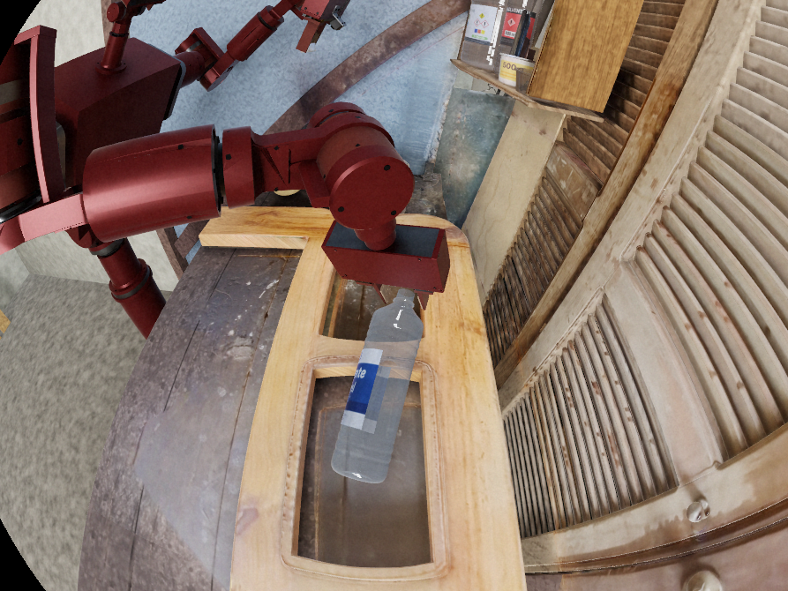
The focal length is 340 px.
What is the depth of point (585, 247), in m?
0.64
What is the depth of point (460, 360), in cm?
52.2
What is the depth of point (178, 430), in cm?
40.0
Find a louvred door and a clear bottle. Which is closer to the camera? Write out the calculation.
Louvred door: pixel (717, 220), depth ≈ 34.2 cm
Clear bottle: pixel (394, 334), depth ≈ 44.0 cm
Depths: 34.2 < 44.0
Closer: louvred door
